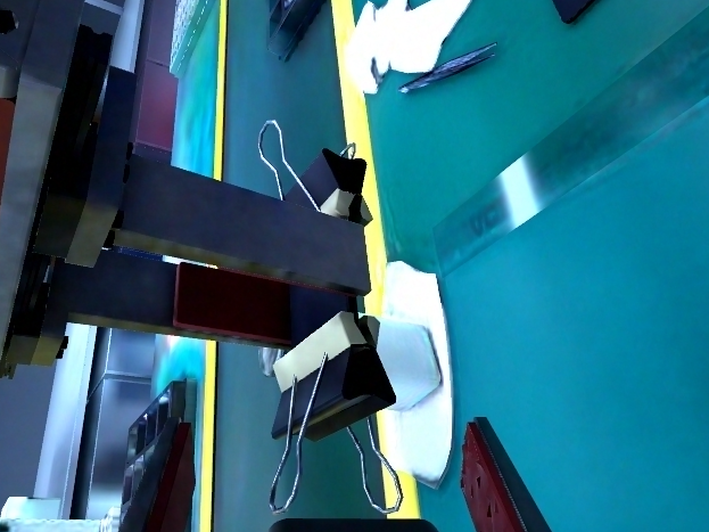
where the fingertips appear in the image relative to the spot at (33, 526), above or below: above
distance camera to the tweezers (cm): 48.7
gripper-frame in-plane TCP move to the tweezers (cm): 12.4 right, 8.6 up
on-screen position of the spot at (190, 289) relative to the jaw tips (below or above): above
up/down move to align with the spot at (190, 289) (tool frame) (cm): 3.5 up
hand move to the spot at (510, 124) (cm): 14.3 right, 4.8 up, 29.5 forward
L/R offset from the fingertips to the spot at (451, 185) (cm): 11.2 right
